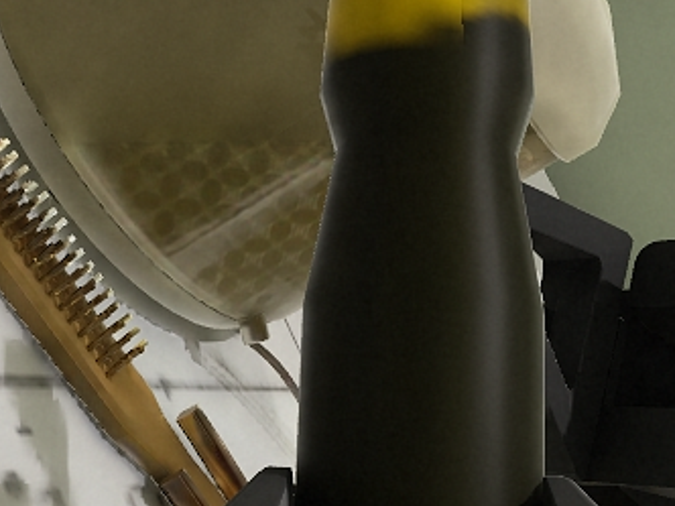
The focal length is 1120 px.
Operator: is the wooden wire brush at (x=86, y=340) further away than 9.8 inches from cam
(1) Yes (2) No
Robot: 1
Operator: Could you tell me how far apart the wooden wire brush at (x=86, y=340) and the brown handled pliers at (x=190, y=423) really are?
(1) 4.3 inches (2) 2.6 inches (3) 1.6 inches (4) 1.0 inches
Robot: 2
Operator: Tell me how far into the scene the brown handled pliers at (x=190, y=423) sits, measured from the camera.
(1) 43.4 inches (2) 21.4 inches (3) 88.0 inches
Robot: 2
Operator: How far does point (x=440, y=240) lie from the point of view of this shot?
(1) 0.7 inches (2) 4.3 inches (3) 1.3 inches (4) 2.4 inches
Robot: 2
Operator: Say the depth of point (x=507, y=137).
(1) 2.0 inches (2) 3.0 inches (3) 4.6 inches (4) 1.3 inches
Robot: 3
Operator: Depth of point (x=196, y=470) from the viewer?
(1) 5.5 inches (2) 10.9 inches (3) 42.2 inches (4) 21.4 inches
Robot: 4
Operator: Not the pixel distance, the real one: how far is point (x=135, y=23) from point (x=440, y=240)?
(1) 17.3 inches (2) 9.2 inches
Robot: 1
